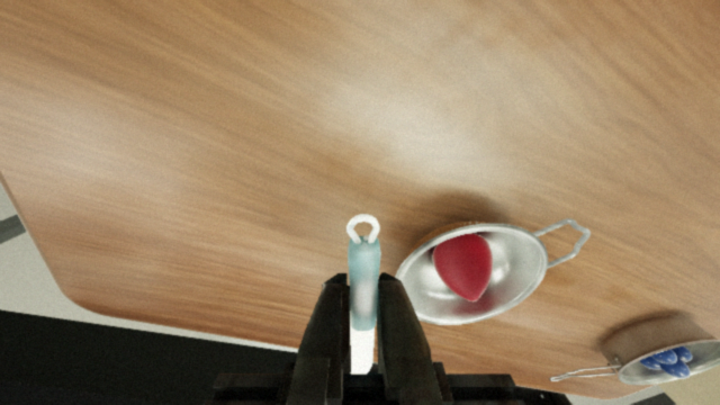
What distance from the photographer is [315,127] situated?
117mm

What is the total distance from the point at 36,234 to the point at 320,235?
0.655 ft

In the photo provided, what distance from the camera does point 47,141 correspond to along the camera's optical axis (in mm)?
117

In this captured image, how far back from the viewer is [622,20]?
0.313 feet

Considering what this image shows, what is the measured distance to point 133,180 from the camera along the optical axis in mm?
130

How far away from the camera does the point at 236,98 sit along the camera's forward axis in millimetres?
108

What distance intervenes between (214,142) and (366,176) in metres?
0.089

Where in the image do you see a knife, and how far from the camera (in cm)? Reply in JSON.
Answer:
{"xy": [368, 254], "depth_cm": 8.1}

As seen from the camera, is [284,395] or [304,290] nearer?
[284,395]

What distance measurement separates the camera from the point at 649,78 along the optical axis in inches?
4.24

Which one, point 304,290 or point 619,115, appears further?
point 304,290

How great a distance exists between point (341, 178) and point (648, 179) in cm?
19.9

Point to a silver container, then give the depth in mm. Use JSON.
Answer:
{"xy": [442, 304], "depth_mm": 174}

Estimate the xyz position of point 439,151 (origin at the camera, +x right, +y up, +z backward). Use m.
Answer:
(0.047, 0.030, -0.125)

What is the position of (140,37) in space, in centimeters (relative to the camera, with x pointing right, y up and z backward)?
(-9.8, 7.4, -9.5)

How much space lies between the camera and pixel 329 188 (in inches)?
5.36

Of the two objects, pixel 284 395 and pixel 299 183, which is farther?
pixel 299 183

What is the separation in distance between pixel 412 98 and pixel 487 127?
4.7 centimetres

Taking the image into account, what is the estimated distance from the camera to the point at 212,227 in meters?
0.150
